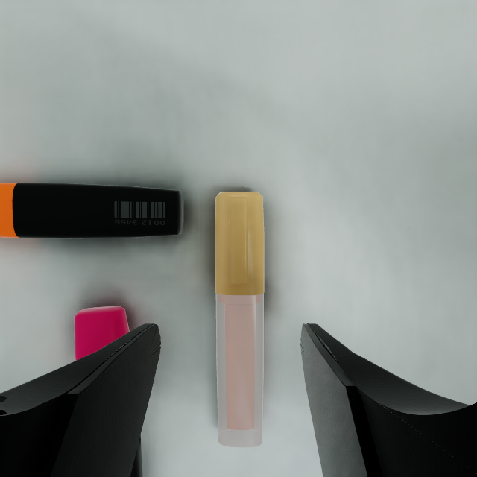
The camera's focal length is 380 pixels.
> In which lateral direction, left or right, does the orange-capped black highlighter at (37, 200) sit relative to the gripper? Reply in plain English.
I'm going with left.
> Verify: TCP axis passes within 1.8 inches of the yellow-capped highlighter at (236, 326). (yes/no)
Yes.
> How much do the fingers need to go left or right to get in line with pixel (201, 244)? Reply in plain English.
Just about 0.6 inches to the left.
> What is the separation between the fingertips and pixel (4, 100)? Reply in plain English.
My estimate: 5.9 inches.
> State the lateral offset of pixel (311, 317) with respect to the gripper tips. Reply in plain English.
Estimate: 1.4 inches to the right.
